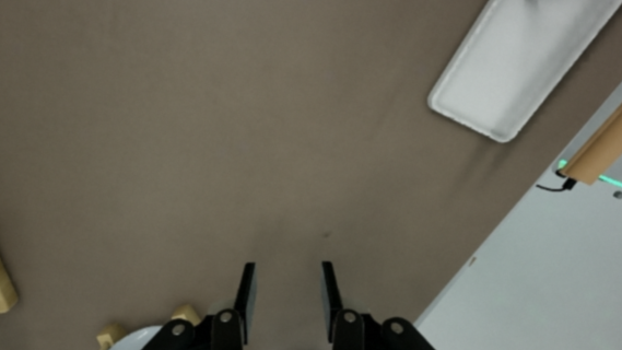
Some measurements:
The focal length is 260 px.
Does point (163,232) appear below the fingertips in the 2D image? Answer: no
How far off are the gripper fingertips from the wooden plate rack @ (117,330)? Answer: 341 mm
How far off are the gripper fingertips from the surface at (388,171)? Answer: 177 mm
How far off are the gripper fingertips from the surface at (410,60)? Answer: 213 mm
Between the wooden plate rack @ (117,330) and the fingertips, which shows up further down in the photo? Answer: the wooden plate rack @ (117,330)
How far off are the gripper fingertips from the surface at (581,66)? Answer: 340 mm
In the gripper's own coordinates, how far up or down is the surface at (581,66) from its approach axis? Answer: up by 134 mm
